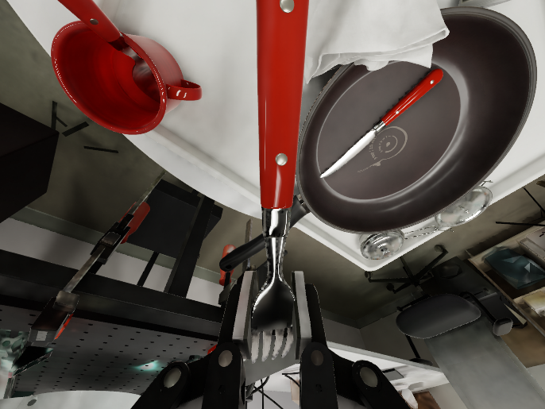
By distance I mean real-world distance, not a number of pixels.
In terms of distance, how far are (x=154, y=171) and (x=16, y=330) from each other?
101.5cm

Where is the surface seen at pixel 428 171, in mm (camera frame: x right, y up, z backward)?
(288, 63, -348)

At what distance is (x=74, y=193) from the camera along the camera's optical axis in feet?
3.925

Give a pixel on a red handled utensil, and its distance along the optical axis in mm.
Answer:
(95,17), 137 mm

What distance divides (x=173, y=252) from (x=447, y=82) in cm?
136.0

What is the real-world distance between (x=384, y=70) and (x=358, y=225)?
249 millimetres

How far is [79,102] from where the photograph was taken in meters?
0.195

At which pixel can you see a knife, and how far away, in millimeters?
[399,108], 268 millimeters

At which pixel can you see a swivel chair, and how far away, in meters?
[452,321], 1.384 meters

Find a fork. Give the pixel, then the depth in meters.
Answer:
(276, 99), 0.070 meters

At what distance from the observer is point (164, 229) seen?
3.643 ft

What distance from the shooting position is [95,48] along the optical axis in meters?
0.200

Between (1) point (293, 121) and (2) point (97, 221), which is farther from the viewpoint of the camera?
(2) point (97, 221)

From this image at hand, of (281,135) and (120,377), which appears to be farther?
(120,377)

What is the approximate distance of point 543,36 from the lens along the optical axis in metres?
0.231

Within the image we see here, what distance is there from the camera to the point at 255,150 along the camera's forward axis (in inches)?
12.30

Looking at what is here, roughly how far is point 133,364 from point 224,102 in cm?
43.7

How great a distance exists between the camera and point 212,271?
1.742m

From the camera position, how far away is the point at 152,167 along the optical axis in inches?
44.00

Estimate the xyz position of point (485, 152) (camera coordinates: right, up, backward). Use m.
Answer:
(0.332, 0.083, -0.291)

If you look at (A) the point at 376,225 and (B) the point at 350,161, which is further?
(A) the point at 376,225
